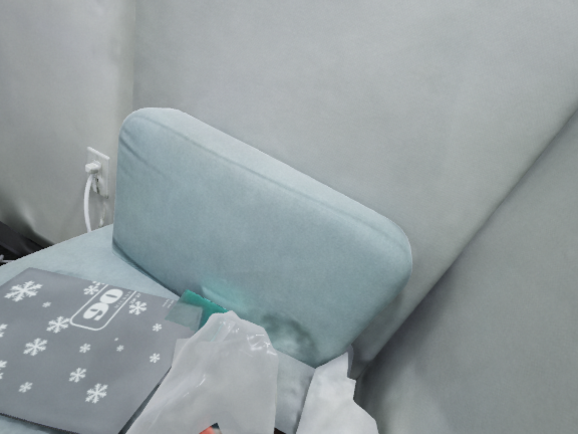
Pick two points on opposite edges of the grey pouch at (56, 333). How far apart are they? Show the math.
Physical span ≈ 19.0 cm
Endpoints: (35, 424), (70, 276)
Span in pixels = √((70 - 35)² + (424 - 276)²) = 152 px
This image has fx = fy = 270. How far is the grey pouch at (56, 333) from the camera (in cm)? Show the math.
Distance from the camera = focal length × physical span / span in pixels = 270 × 19.0 / 152 = 33.8 cm
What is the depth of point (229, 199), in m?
0.377
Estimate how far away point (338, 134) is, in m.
0.403
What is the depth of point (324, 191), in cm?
37.7
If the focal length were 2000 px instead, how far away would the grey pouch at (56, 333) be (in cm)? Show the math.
Distance from the camera = focal length × physical span / span in pixels = 2000 × 19.0 / 152 = 250.0 cm
